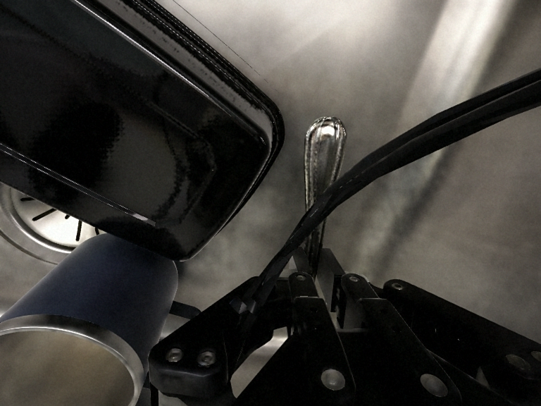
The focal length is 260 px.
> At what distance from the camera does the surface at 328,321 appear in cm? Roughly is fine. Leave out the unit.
9
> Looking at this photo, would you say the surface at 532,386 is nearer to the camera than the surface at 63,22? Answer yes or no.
yes
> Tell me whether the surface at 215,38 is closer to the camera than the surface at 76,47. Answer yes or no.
no
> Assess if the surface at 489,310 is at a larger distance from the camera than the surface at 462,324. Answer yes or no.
yes
